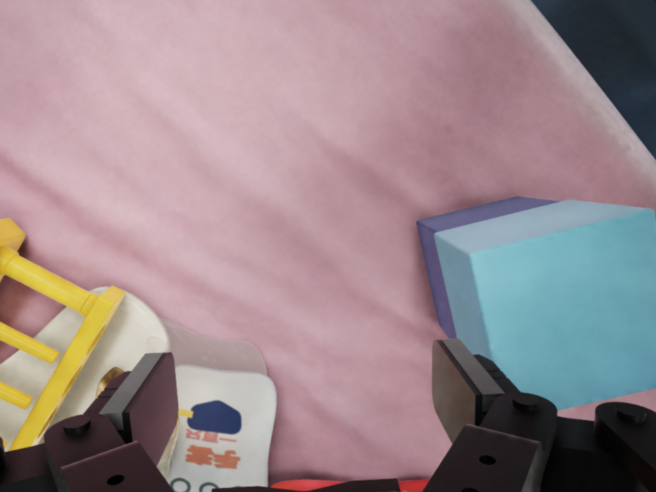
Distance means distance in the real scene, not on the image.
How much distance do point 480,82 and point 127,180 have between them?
0.231 meters

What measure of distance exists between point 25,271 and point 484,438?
0.297 meters

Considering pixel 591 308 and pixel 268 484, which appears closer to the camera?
pixel 591 308

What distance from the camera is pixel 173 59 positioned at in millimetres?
320

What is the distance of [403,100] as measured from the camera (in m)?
0.322

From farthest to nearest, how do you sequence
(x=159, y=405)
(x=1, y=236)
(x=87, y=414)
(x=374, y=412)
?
(x=374, y=412)
(x=1, y=236)
(x=159, y=405)
(x=87, y=414)

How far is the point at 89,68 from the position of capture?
32.1 centimetres

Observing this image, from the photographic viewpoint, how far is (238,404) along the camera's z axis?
340 mm

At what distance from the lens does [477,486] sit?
7.4cm

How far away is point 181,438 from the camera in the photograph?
34.2 cm

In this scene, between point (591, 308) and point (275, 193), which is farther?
point (275, 193)

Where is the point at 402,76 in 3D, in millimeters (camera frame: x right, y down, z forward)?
(46, -105, 320)

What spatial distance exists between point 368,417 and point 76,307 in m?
0.200

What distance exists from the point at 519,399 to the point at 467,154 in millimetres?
243

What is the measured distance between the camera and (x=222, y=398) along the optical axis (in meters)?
0.340

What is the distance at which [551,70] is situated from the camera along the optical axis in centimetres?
31.9

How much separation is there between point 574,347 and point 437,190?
150 millimetres

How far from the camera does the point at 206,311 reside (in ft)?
1.122

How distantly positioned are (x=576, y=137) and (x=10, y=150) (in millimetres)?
358

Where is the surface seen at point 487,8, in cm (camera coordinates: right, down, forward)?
(9.7, -14.4, 31.5)

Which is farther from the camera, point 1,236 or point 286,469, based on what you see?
point 286,469

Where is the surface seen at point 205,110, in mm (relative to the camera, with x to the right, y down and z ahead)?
(-77, -85, 324)

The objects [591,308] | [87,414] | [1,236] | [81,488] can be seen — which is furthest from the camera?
[1,236]
